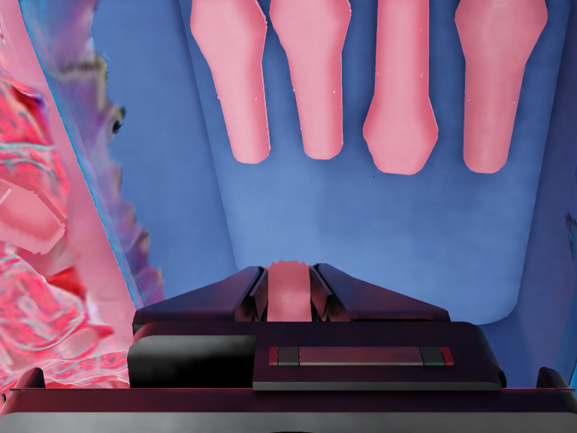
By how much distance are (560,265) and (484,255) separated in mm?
53

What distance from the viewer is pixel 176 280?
30.8cm

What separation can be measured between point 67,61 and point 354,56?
101 mm

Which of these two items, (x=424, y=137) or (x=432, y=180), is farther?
(x=432, y=180)

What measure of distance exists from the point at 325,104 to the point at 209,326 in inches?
5.62

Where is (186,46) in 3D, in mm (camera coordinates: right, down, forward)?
(-40, -66, 266)

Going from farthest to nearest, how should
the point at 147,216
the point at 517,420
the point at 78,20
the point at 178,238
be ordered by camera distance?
the point at 178,238, the point at 147,216, the point at 78,20, the point at 517,420

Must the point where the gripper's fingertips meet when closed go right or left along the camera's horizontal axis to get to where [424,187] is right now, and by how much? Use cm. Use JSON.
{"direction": "right", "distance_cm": 5.6}

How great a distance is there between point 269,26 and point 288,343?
0.155 metres

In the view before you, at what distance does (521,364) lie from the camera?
1.031 feet

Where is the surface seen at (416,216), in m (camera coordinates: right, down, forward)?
(0.056, 0.000, 0.299)

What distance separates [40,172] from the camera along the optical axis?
267 mm

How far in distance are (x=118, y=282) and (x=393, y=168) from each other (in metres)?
0.127

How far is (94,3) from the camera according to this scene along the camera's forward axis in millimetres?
217

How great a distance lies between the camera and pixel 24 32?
0.710ft

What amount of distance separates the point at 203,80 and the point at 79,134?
65 mm

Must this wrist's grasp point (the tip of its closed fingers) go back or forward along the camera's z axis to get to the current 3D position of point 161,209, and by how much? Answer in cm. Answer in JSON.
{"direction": "forward", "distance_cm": 6.5}

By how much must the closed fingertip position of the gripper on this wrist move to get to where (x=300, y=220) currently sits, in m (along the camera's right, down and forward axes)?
(0.005, -0.021, 0.102)

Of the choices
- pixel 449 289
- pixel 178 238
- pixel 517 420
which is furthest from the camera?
pixel 449 289

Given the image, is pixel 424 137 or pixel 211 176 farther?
pixel 211 176

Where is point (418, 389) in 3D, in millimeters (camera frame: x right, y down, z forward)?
(23, 30, 118)

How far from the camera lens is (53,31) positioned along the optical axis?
20.7 cm

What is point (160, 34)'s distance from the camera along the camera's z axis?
251mm

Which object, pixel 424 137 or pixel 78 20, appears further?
pixel 424 137

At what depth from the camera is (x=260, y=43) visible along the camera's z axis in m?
0.254

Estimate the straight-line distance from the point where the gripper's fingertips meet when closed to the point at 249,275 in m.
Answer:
0.031

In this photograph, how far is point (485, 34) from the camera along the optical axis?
22.1 centimetres
